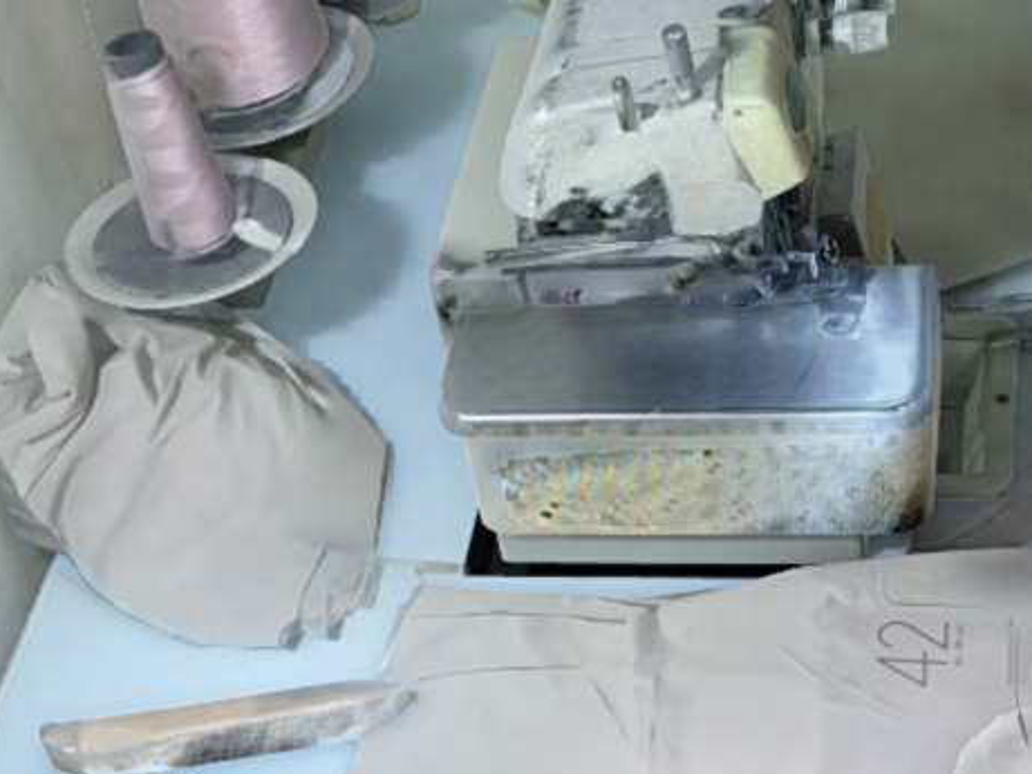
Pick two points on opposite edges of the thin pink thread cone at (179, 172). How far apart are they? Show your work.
True size ≈ 11.1 cm
Edge pixels: (137, 29), (202, 250)
Size in the image = √((202 − 137)² + (250 − 29)²) = 230 px
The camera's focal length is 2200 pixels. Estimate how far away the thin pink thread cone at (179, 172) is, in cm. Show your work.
Depth = focal length × true size / size in the image = 2200 × 11.1 / 230 = 106.2 cm
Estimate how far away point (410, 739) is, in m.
0.992
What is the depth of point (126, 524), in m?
1.097
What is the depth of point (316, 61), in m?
1.186
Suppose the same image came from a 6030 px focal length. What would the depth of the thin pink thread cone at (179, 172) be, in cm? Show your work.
Depth = focal length × true size / size in the image = 6030 × 11.1 / 230 = 291.0 cm
